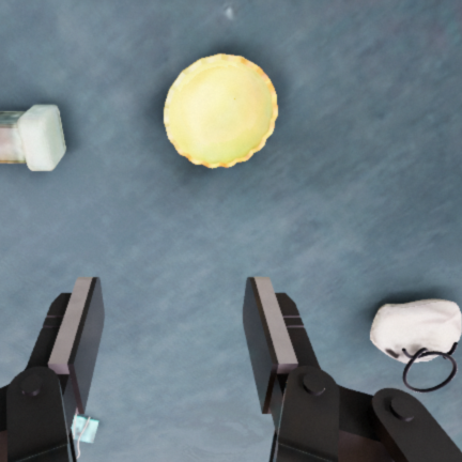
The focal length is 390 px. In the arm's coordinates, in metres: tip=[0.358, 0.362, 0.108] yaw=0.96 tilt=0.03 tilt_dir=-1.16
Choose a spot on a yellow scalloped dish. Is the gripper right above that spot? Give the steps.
Yellow scalloped dish: at (242, 97)
Where the gripper would land: (176, 191)
Offset right in the image ~ 0.028 m
Offset up in the image ~ 0.048 m
Image right, in the arm's axes = (cos(yaw), sin(yaw)) = (cos(0.96), sin(0.96)) = (0.574, 0.819)
Image up, in the arm's axes = (-sin(yaw), cos(yaw)) = (-0.819, 0.574)
Move = offset right * image right + offset up * image up = 0.028 * (0.574, 0.819) + 0.048 * (-0.819, 0.574) = (-0.023, 0.050) m
Target = tip + move = (0.358, 0.362) + (-0.023, 0.050) = (0.335, 0.412) m
Length of the move = sqrt((-0.023)**2 + 0.050**2) = 0.055 m
Lined up (within 0.02 m)? 0.055 >= 0.02, so no
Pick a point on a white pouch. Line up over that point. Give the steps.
White pouch: at (418, 336)
Where the gripper would land: (176, 191)
Offset right in the image ~ 0.141 m
Offset up in the image ~ -0.085 m
Image right, in the arm's axes = (cos(yaw), sin(yaw)) = (cos(0.96), sin(0.96)) = (0.574, 0.819)
Image up, in the arm's axes = (-sin(yaw), cos(yaw)) = (-0.819, 0.574)
Move = offset right * image right + offset up * image up = 0.141 * (0.574, 0.819) + (-0.085) * (-0.819, 0.574) = (0.151, 0.067) m
Target = tip + move = (0.358, 0.362) + (0.151, 0.067) = (0.509, 0.429) m
Length of the move = sqrt(0.151**2 + 0.067**2) = 0.165 m
Lined up before the move (within 0.02 m)? 0.165 >= 0.02, so no
